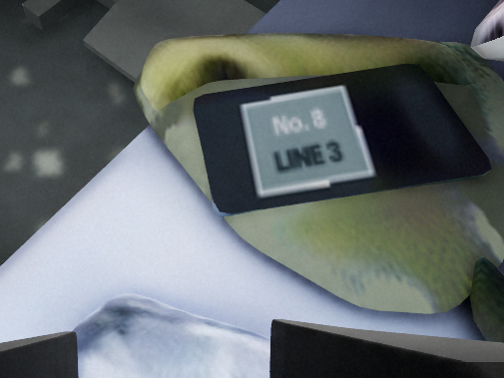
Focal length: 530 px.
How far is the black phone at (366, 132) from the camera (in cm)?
30.0
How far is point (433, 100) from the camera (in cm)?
30.6
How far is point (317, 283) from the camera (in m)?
0.274
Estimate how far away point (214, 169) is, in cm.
29.9
